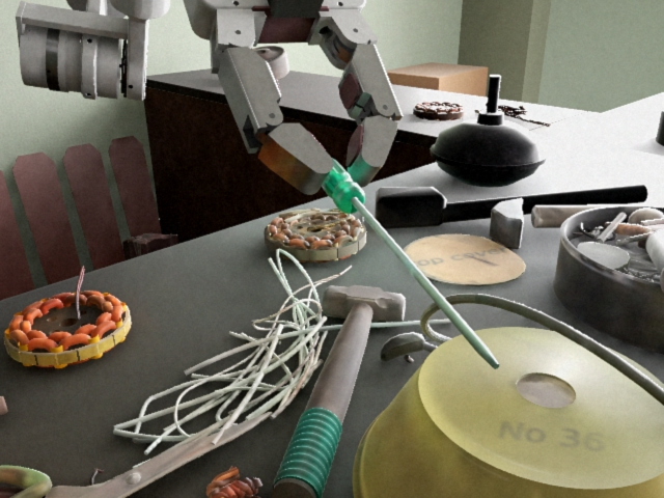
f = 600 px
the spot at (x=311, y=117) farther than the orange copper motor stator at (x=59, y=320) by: 104.6 cm.
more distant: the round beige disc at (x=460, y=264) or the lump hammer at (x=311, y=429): The round beige disc.
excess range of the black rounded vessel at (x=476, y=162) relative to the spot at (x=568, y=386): 60.5 cm.
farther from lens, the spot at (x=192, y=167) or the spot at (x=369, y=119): The spot at (x=192, y=167).
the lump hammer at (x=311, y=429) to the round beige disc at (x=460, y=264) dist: 37.0 cm.
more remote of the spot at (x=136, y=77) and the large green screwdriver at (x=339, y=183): The spot at (x=136, y=77).
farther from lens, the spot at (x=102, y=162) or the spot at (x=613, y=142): The spot at (x=102, y=162).
